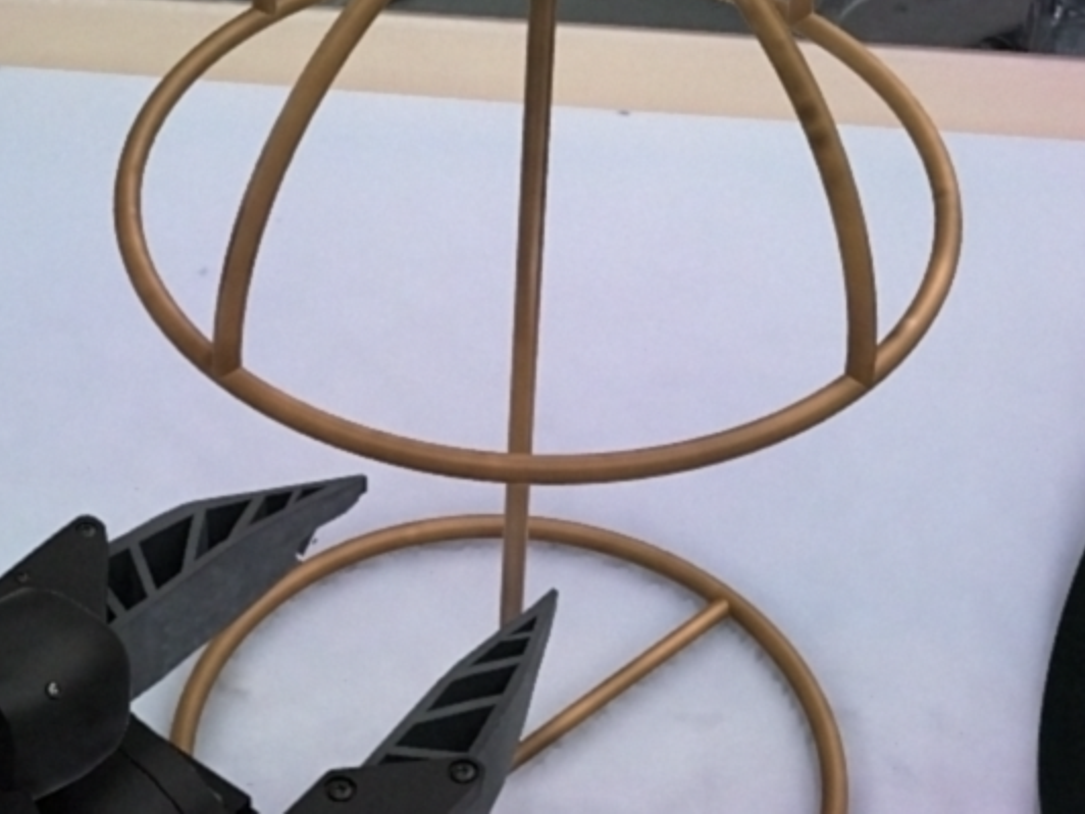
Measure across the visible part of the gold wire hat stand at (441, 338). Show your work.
True size ≈ 13.3 cm
Edge pixels: (149, 312), (883, 379)
Size in the image = √((883 − 149)² + (379 − 312)²) = 737 px
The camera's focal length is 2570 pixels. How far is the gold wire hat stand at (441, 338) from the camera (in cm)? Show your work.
Distance = focal length × true size ÷ size in the image = 2570 × 13.3 ÷ 737 = 46.4 cm
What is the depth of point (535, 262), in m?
0.51
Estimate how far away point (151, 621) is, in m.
0.51
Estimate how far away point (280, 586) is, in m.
0.66
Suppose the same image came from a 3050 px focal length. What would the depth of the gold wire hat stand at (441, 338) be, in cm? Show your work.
Distance = focal length × true size ÷ size in the image = 3050 × 13.3 ÷ 737 = 55.0 cm
